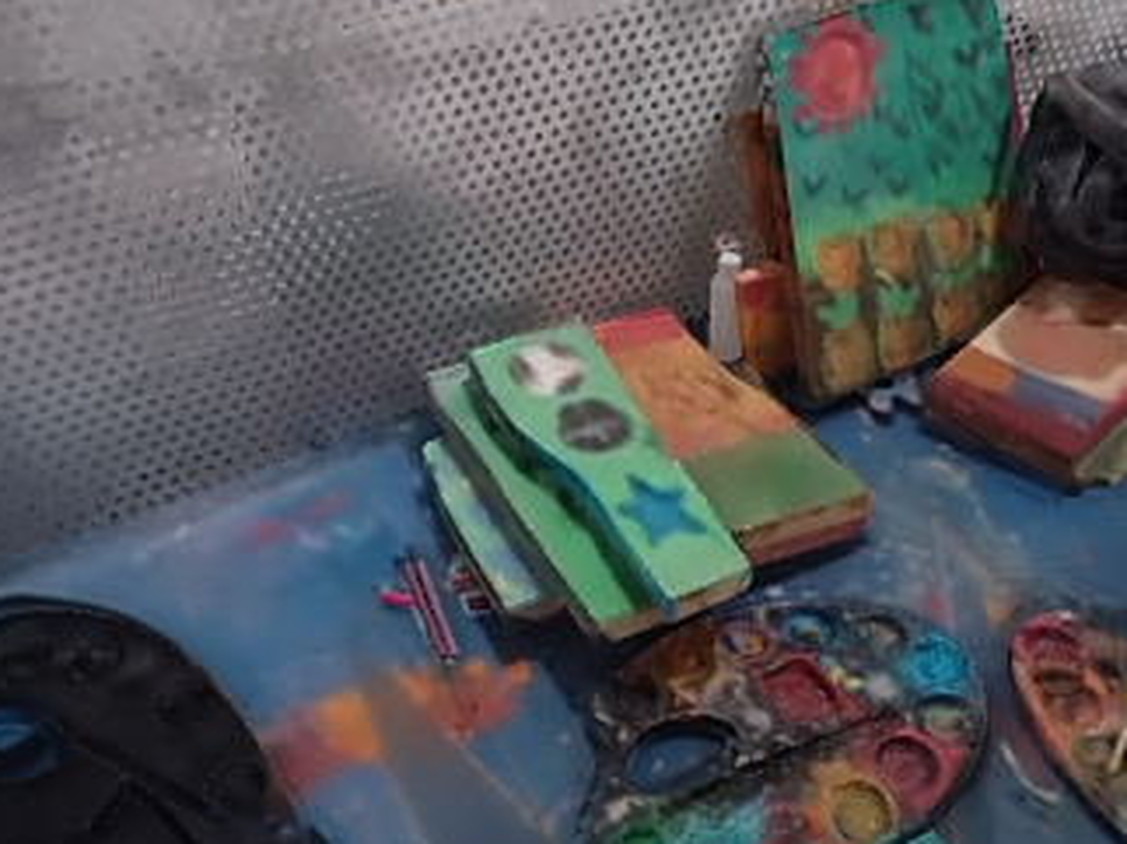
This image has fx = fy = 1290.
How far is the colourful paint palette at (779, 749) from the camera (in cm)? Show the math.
Physical span ≈ 16.9 cm
Endpoints: (616, 749), (979, 749)
Apparent span = 979 − 616 = 363 px
Depth = focal length × physical span / apparent span = 1290 × 16.9 / 363 = 60.1 cm
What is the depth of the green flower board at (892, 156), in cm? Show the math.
Physical span ≈ 22.9 cm
Endpoints: (871, 3), (922, 360)
Apparent span = √((922 − 871)² + (360 − 3)²) = 361 px
Depth = focal length × physical span / apparent span = 1290 × 22.9 / 361 = 81.8 cm
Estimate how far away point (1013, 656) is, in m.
0.643
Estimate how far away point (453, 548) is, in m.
0.729
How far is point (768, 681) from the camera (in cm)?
64.3
